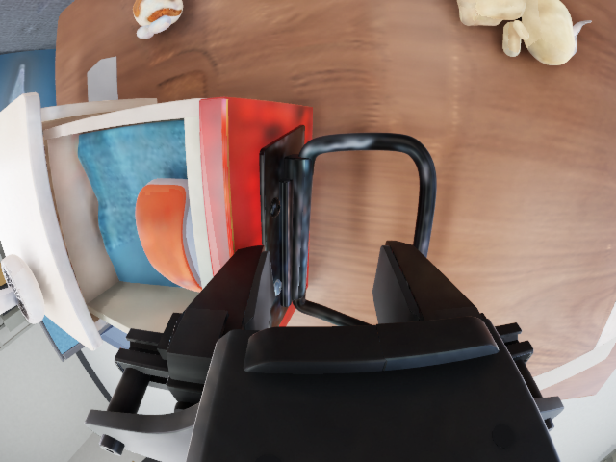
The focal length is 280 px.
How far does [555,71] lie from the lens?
94 mm

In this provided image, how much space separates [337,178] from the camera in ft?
0.51

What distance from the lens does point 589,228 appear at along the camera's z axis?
116 millimetres

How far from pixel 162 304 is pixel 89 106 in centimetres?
12.5

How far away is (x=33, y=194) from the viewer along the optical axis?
0.09m

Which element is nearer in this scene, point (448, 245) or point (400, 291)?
point (400, 291)

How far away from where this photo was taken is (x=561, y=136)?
0.11 metres

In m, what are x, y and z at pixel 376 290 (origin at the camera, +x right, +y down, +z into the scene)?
(0.023, 0.020, 0.092)

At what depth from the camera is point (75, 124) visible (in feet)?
0.29

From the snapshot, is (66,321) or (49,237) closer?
(49,237)

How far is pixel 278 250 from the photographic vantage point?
11.9cm

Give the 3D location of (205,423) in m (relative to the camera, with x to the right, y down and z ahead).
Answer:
(-0.007, 0.013, 0.016)

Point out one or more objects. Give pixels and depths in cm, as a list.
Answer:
- pale yellow plush toy (537, 26): 7.5 cm

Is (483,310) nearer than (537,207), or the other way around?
(537,207)

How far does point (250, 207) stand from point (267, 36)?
11.1 centimetres

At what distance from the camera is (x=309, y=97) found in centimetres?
14.2

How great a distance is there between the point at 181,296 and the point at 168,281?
1.4 cm

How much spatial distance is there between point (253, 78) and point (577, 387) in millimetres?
379
